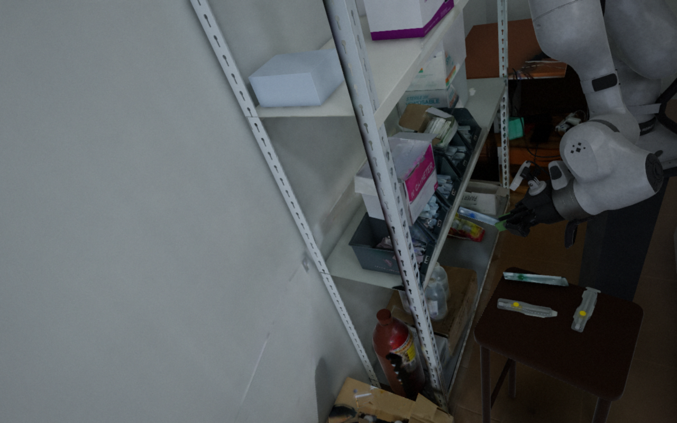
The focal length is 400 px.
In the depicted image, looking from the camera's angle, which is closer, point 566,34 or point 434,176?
point 566,34

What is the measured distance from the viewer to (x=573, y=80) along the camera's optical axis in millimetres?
2025

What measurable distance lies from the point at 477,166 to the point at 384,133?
1.546m

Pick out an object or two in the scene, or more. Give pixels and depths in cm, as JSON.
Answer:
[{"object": "stool", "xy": [596, 361], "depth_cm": 82.4}, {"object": "white shelf rack", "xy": [364, 72], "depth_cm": 67.3}, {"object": "dark red bottle", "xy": [404, 365], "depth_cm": 136.4}, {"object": "box", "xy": [300, 88], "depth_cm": 79.9}, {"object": "blue medical packet", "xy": [492, 222], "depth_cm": 101.7}]

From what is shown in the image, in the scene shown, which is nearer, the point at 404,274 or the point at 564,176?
the point at 564,176

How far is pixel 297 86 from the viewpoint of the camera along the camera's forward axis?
0.800 meters

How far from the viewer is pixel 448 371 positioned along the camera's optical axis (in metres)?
1.554

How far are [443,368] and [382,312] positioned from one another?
0.478 meters

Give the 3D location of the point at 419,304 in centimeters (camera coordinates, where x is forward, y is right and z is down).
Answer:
(107.3, 21.6, 24.8)

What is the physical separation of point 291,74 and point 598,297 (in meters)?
0.847

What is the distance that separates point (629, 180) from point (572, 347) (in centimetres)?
37.6

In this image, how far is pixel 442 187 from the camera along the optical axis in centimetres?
127.3

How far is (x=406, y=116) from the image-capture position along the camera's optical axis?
4.473 ft

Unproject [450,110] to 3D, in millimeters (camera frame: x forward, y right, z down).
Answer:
(1480, 415, -372)

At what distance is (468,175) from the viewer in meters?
1.358

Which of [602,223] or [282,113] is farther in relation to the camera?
[602,223]

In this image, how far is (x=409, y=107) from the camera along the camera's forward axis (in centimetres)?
136.9

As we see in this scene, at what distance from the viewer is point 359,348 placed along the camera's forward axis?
1.457 metres
